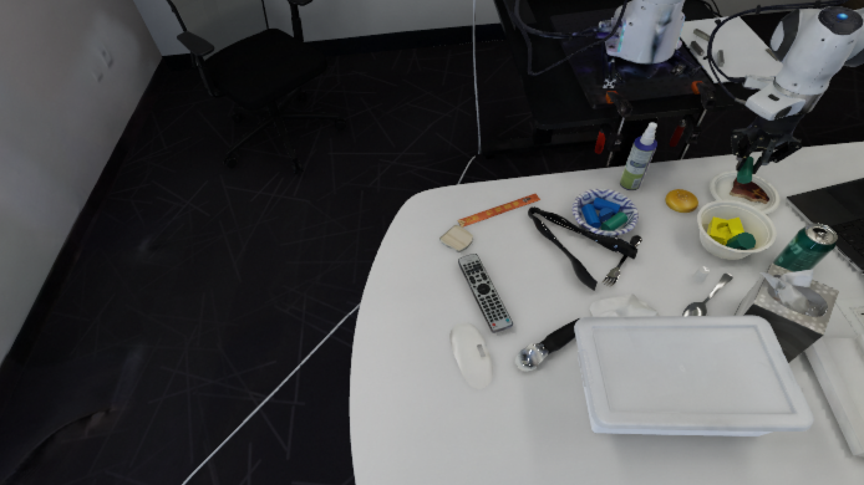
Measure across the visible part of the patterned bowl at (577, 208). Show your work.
Real span ~ 15.2 cm
Edges: (572, 212), (638, 212)
Span in pixels = 638 - 572 = 66 px
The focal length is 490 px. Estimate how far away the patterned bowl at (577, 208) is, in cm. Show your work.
Distance from the camera = focal length * real span / span in pixels = 490 * 15.2 / 66 = 112.8 cm
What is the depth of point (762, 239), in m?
1.073
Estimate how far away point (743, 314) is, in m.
0.916
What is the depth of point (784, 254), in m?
1.025
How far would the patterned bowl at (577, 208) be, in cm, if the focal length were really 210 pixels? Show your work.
Distance from the camera = focal length * real span / span in pixels = 210 * 15.2 / 66 = 48.4 cm
